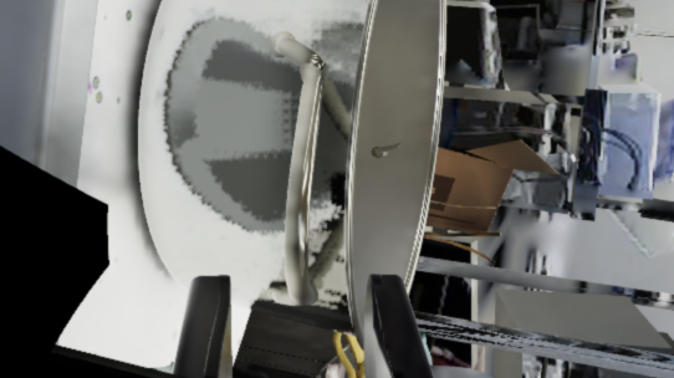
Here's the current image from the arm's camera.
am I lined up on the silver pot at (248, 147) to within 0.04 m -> Yep
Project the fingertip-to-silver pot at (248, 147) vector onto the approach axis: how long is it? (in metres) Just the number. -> 0.040
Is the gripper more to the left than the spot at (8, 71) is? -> Nope
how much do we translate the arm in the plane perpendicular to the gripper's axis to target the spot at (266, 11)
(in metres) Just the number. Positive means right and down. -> [-0.007, -0.048]
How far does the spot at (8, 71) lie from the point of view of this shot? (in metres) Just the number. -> 0.175
